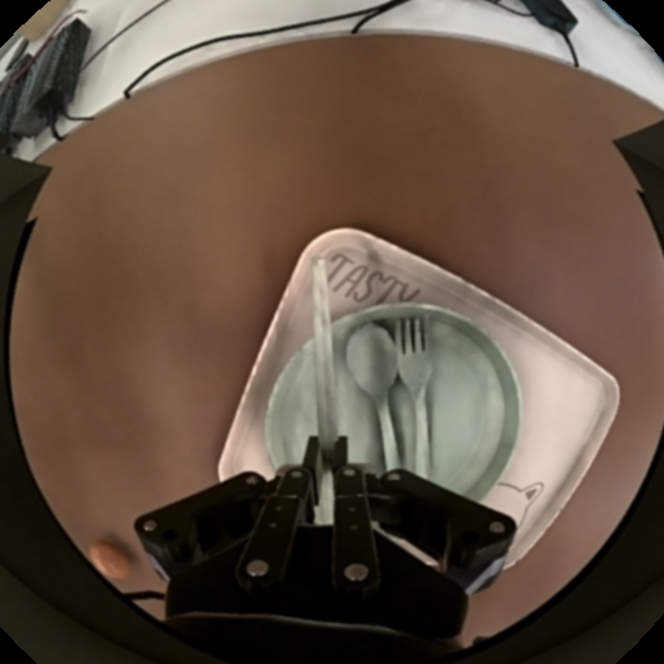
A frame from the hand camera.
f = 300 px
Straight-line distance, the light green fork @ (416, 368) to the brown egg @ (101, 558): 0.411 metres.
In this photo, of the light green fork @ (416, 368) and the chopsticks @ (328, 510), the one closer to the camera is the chopsticks.
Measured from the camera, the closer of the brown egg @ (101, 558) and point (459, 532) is point (459, 532).
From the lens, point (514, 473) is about 0.207 metres away.
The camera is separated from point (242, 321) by 0.209 metres.
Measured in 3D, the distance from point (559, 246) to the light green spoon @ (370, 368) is 0.188 metres.
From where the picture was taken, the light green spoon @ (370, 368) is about 0.198 metres away.
